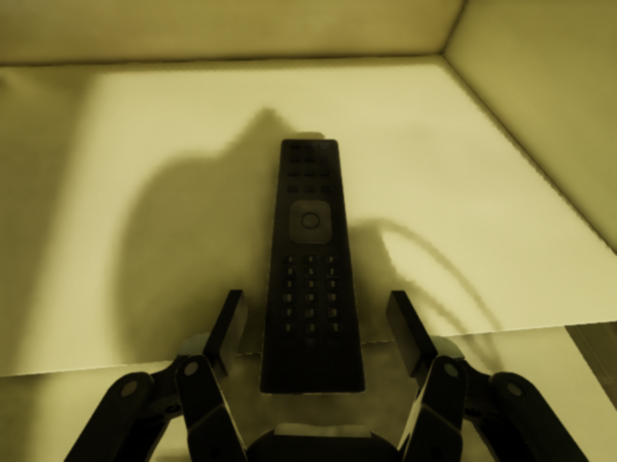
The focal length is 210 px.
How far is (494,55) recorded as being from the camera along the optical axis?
0.25 meters

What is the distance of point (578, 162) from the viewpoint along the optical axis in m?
0.18

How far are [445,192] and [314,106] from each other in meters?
0.18

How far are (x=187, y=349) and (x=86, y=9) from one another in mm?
434

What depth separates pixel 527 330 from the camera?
146 millimetres

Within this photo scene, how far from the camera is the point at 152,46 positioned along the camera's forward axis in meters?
0.30

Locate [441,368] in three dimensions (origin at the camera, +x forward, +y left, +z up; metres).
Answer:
(0.079, -0.050, -0.052)

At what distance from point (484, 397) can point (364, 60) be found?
1.329ft

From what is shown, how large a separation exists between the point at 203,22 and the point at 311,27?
0.479 feet

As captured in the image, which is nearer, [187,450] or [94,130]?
[187,450]

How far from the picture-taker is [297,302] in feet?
0.38

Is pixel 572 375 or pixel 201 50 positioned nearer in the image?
pixel 572 375

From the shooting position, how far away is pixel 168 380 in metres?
0.08

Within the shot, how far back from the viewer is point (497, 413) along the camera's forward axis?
7.4 cm

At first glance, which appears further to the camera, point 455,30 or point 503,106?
point 455,30

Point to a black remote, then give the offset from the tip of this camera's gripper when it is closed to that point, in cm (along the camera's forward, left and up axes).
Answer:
[305,310], offset (-2.1, 0.7, -0.9)

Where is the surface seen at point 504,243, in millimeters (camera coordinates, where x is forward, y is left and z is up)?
(165, -155, -10)

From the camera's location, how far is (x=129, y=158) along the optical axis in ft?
0.68
